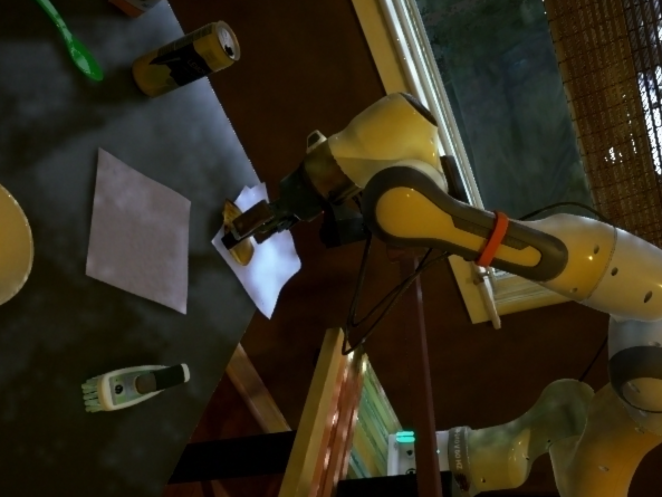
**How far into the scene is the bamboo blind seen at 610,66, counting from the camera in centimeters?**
about 136.2 centimeters

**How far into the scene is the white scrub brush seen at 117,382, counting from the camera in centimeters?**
about 57.4 centimeters

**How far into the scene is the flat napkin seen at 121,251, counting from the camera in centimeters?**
about 66.3 centimeters

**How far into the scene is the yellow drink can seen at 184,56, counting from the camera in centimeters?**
about 73.0 centimeters

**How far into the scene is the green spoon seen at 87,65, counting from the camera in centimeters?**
about 69.1 centimeters

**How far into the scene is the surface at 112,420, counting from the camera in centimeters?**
about 59.3 centimeters

